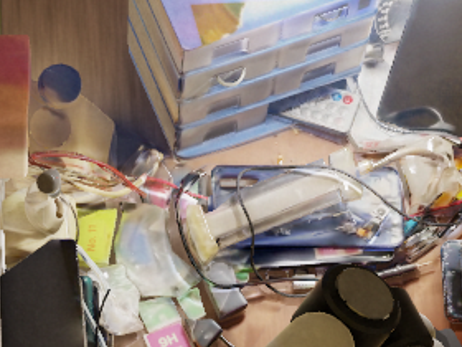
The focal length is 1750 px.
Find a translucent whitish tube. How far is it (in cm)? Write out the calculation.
Position in the image: (291, 192)
Endpoints: (247, 211), (348, 176)
Span in the image = √((348 − 247)² + (211 − 176)²) = 107 px
True span ≈ 9.4 cm
Distance = focal length × true span / span in the image = 1750 × 9.4 / 107 = 153.7 cm
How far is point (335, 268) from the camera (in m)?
1.256
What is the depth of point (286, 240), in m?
1.580
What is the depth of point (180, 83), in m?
1.499
